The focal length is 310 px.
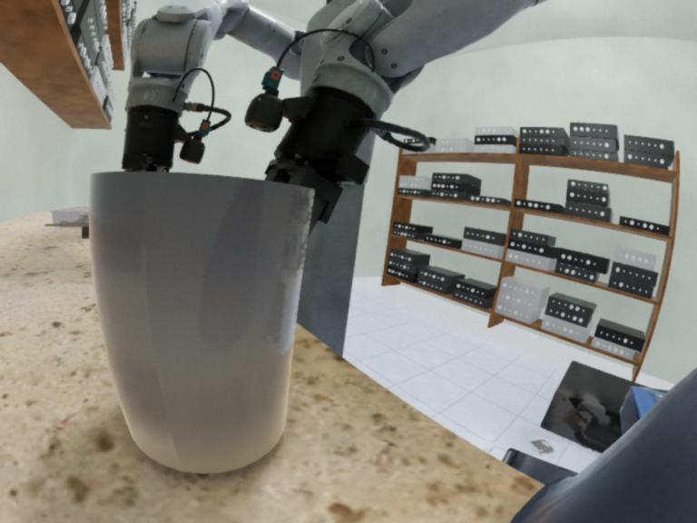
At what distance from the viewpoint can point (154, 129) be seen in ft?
0.898

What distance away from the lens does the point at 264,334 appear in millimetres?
79

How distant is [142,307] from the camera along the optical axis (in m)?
0.060

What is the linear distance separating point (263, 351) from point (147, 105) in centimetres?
33.3

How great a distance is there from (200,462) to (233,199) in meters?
0.081

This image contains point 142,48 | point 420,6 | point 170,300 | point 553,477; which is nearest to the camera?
point 170,300

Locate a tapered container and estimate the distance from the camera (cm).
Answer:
[209,340], 6.7 cm

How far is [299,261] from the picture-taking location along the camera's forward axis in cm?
9.0

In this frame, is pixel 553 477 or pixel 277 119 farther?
pixel 553 477

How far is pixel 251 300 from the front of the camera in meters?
0.073

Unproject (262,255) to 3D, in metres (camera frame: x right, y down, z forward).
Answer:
(-0.021, -0.001, 0.072)

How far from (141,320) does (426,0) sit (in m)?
0.309

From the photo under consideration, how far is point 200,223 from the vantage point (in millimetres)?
60

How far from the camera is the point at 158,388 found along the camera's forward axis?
65 millimetres

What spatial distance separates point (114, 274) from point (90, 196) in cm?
2.4

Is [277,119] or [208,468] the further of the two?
[277,119]

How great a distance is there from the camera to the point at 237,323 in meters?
0.071

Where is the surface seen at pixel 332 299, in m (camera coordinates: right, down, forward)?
(-0.031, 0.074, 0.600)
